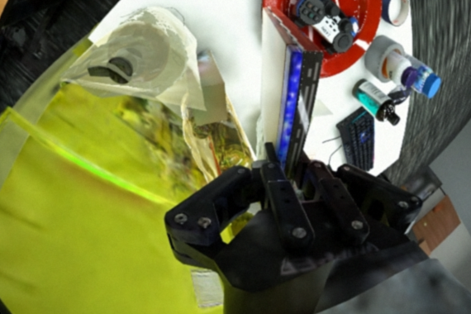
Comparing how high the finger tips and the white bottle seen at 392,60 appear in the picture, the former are lower.
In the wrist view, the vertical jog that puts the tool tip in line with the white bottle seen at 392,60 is 3.8 inches up.
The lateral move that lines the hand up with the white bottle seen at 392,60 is 11.3 inches right.
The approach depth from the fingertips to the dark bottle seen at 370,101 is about 9.6 inches.
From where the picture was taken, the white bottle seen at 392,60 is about 13.3 inches away.
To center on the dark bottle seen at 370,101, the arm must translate right.
